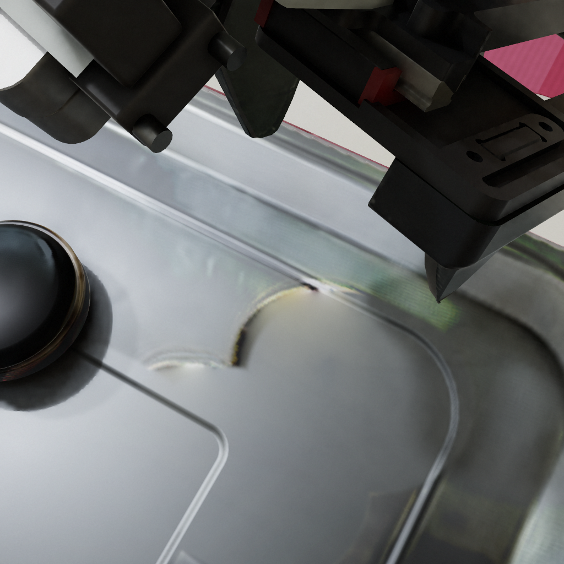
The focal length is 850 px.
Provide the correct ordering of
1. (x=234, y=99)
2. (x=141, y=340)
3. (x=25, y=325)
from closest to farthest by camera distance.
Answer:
(x=234, y=99) → (x=25, y=325) → (x=141, y=340)

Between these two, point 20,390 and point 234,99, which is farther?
point 20,390

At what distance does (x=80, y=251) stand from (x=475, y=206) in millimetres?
256

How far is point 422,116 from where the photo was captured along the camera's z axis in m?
0.161

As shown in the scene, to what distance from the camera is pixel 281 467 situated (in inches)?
12.86

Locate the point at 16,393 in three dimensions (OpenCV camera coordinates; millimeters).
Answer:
(-108, 45, 346)

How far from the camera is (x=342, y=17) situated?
0.151 m

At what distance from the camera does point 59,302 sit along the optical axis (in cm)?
33.3

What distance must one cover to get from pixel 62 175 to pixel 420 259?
166mm

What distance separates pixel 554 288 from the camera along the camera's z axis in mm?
343

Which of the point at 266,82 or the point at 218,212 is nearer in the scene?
the point at 266,82

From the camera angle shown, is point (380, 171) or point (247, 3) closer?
point (247, 3)

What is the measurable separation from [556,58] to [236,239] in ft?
3.915

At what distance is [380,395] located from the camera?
13.24 inches

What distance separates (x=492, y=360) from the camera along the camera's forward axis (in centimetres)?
33.9

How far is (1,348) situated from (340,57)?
21.7cm

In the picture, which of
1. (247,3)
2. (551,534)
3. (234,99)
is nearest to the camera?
(247,3)

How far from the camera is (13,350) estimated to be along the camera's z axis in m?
0.325

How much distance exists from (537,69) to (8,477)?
4.146 ft

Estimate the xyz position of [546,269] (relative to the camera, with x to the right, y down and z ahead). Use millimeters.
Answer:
(107, -5, 345)

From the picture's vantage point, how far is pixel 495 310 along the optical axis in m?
0.347

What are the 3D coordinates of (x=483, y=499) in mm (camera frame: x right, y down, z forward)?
(75, 81, 317)

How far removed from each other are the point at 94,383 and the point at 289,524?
0.320ft
